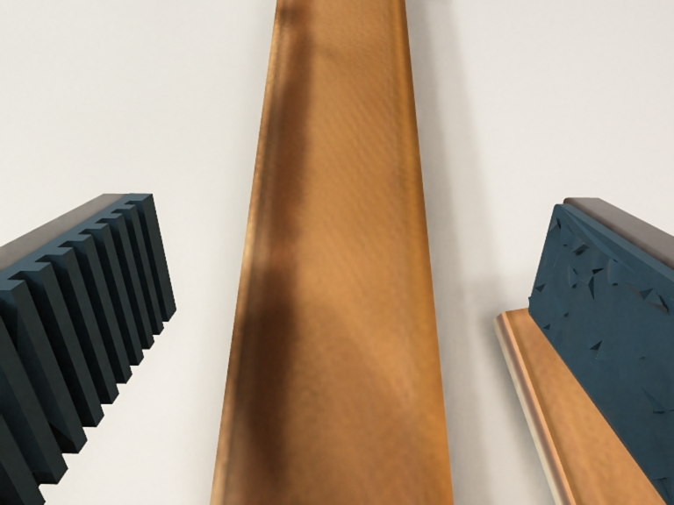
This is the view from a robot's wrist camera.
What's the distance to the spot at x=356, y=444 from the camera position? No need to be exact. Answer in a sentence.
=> In this image, the depth of the spot at x=356, y=444 is roughly 8 centimeters.
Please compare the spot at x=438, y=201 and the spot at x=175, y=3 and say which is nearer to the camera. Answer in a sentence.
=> From the camera's viewpoint, the closer of the spot at x=438, y=201 and the spot at x=175, y=3 is the spot at x=438, y=201.
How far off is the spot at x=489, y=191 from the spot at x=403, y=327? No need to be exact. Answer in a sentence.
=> Going straight from the spot at x=403, y=327 to the spot at x=489, y=191 covers 7 centimeters.
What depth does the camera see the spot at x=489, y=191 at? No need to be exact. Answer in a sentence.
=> Along the camera's viewing axis, the spot at x=489, y=191 is 14 centimeters out.
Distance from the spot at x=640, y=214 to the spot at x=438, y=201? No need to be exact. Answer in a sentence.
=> Going straight from the spot at x=438, y=201 to the spot at x=640, y=214 covers 7 centimeters.
